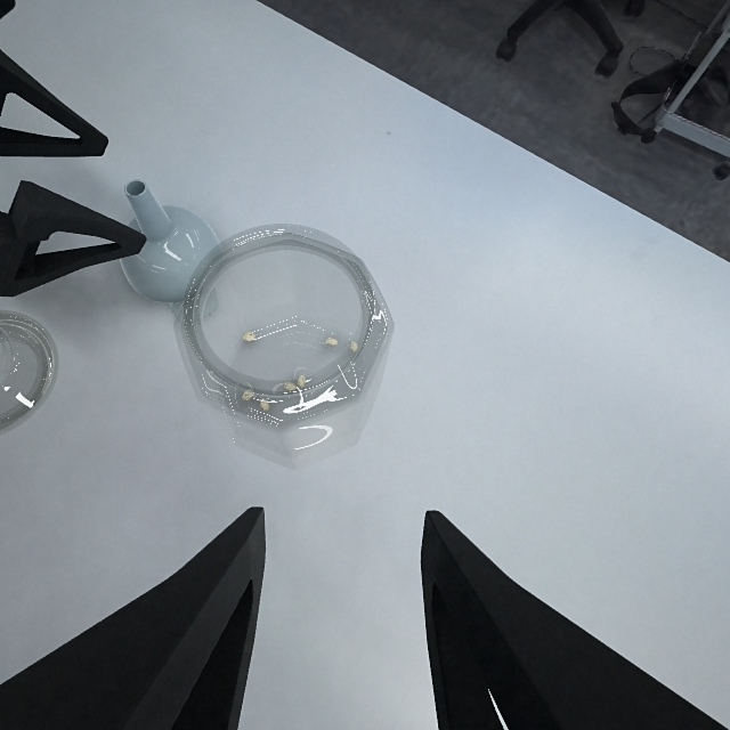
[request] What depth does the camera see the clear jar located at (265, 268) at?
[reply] 325 millimeters.
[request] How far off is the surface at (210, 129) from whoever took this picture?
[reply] 472 millimeters.
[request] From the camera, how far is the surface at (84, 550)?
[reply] 340 millimeters.
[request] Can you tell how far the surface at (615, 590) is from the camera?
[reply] 347 millimeters.
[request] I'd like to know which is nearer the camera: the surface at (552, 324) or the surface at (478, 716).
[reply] The surface at (478, 716).
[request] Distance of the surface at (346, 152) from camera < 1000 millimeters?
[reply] Yes.
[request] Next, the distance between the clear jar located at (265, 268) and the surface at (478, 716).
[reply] 280 millimeters.
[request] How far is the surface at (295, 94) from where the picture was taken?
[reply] 493 millimeters.
